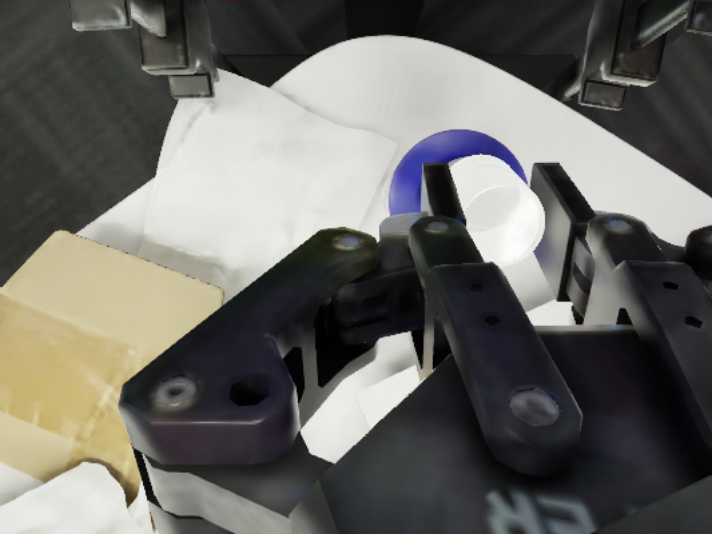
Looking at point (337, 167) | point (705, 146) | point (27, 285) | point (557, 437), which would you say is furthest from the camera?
point (705, 146)

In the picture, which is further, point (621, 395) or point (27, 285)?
point (27, 285)

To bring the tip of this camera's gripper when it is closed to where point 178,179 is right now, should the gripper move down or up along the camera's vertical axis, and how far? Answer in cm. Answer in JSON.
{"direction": "up", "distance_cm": 2.9}

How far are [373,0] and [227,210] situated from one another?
330 mm

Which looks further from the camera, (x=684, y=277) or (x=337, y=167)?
(x=337, y=167)

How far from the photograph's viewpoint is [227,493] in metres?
0.080

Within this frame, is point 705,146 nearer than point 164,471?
No

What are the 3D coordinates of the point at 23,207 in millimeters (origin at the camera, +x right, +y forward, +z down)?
(-572, 1080, -102)

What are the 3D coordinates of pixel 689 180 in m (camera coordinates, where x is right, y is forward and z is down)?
(0.590, 1.058, -0.152)

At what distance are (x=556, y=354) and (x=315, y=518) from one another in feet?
0.146

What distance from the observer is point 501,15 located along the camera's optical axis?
3.425 ft

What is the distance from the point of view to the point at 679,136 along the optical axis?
105.3 cm

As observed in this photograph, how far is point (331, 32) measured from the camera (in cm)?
105.1

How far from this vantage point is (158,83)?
1.062 metres

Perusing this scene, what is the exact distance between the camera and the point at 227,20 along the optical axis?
3.454 ft

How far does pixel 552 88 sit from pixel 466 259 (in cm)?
29.8

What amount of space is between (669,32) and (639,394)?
1163 mm

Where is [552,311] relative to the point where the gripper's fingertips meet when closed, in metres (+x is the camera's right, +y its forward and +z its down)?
(0.065, 0.144, 0.043)

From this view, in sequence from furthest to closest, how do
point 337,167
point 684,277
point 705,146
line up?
point 705,146
point 337,167
point 684,277

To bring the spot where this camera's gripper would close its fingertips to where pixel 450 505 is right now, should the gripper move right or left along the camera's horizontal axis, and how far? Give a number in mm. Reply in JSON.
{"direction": "left", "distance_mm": 25}

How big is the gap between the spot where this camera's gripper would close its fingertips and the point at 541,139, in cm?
20.2

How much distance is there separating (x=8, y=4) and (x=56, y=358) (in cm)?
99.8

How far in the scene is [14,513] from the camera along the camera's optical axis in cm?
27.9

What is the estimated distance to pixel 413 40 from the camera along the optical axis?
0.347 metres

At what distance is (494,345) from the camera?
0.272 ft

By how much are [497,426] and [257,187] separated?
29.5 centimetres

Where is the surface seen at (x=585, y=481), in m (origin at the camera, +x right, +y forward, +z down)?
(0.027, 0.071, 0.025)
